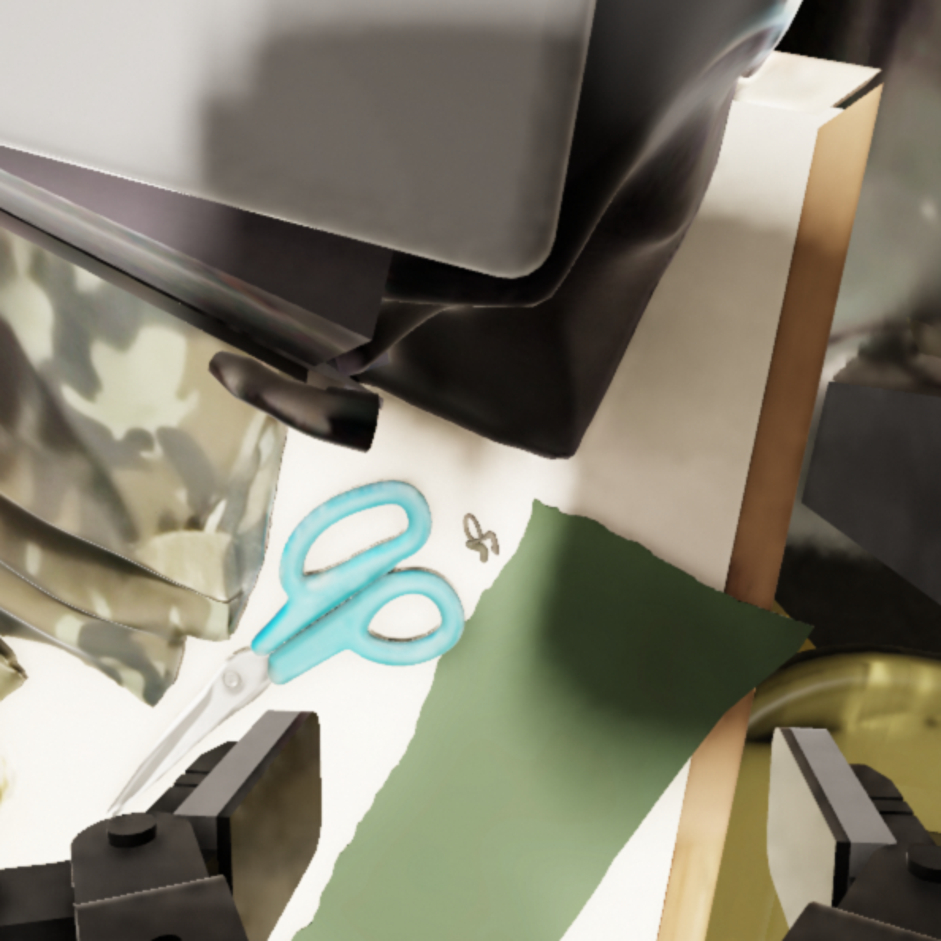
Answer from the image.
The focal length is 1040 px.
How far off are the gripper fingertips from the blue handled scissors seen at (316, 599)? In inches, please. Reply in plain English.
The blue handled scissors seen at (316, 599) is located 12.3 inches from the end effector's fingertips.

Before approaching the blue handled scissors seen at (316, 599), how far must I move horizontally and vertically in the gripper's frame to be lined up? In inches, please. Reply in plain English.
The in-plane displacement from the gripper axis to the blue handled scissors seen at (316, 599) amounts to 4.4 inches to the left and 1.9 inches down.

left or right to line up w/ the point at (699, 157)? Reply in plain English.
For alignment with the point at (699, 157), the direction of travel is right.

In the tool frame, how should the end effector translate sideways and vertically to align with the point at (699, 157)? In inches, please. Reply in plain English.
Aligning the claw with the point at (699, 157) in the end effector's frame takes 1.8 inches to the right and 5.2 inches up.

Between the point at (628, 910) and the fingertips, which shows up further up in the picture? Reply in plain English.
In the picture, the fingertips appear further up.

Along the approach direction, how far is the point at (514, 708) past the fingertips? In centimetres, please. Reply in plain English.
In the gripper's forward direction, the gap from the tips to the point at (514, 708) measures 29.6 centimetres.

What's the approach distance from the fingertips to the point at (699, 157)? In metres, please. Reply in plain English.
The fingertips would come level with the point at (699, 157) after a forward move of 0.275 metres.

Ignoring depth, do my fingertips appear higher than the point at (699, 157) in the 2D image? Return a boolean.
False.

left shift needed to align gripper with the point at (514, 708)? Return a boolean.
true

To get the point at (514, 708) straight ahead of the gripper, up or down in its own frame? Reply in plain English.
For pointing at the point at (514, 708), the required vertical shift in gripper coordinates is down.

